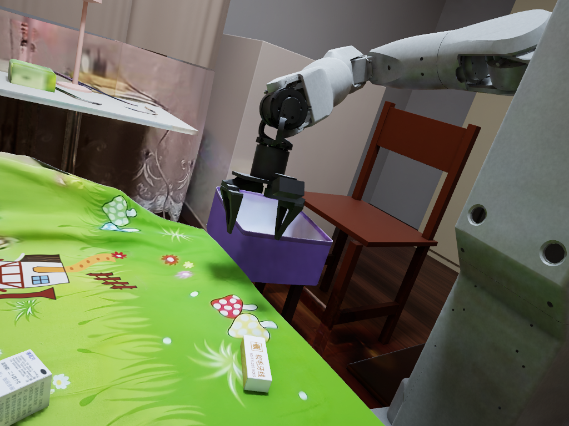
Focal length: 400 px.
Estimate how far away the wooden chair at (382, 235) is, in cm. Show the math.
Physical size ≈ 54.0 cm
Edges: (305, 206), (427, 252)
Apparent size = sqrt((427 - 305)^2 + (252 - 206)^2) = 130 px
Distance = focal length * physical size / apparent size = 400 * 54.0 / 130 = 166.2 cm
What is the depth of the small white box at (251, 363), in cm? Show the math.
Physical size ≈ 3.4 cm
Edges: (241, 365), (268, 362)
Apparent size = sqrt((268 - 241)^2 + (365 - 362)^2) = 27 px
Distance = focal length * physical size / apparent size = 400 * 3.4 / 27 = 50.4 cm
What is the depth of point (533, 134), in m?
0.541
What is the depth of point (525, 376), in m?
0.569
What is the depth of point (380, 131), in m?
1.862
